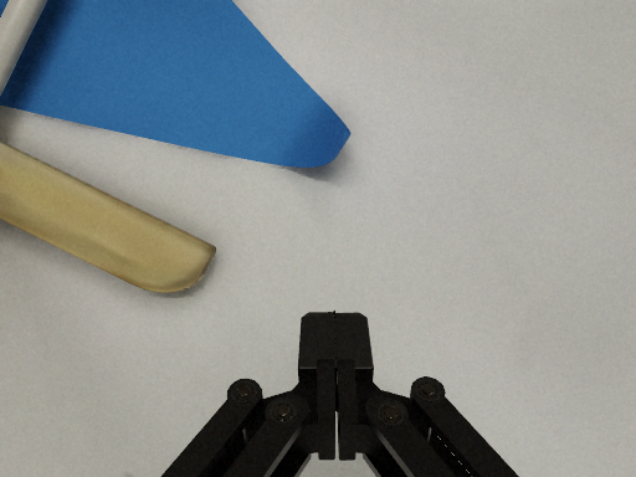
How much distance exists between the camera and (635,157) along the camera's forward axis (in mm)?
246

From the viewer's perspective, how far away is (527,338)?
0.809 feet

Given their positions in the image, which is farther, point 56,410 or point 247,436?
point 56,410

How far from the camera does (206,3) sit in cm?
24.3

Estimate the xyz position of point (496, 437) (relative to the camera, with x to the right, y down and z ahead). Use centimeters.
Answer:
(8.0, 9.0, 24.7)

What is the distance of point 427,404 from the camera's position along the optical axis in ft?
0.38

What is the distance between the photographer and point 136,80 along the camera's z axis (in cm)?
24.5

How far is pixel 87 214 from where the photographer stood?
0.777ft

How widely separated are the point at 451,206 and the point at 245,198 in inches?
3.65

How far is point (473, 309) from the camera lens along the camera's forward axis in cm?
24.7

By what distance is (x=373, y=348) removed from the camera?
9.73 inches

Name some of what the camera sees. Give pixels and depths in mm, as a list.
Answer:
- wooden stand (104,245): 237 mm

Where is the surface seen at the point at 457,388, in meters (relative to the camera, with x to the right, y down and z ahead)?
(0.063, 0.067, 0.247)

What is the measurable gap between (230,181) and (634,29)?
19.3 cm

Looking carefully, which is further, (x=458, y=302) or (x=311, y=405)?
(x=458, y=302)

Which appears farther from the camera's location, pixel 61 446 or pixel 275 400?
pixel 61 446

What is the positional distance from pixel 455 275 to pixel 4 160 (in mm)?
204

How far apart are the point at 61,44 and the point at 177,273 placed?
0.12m
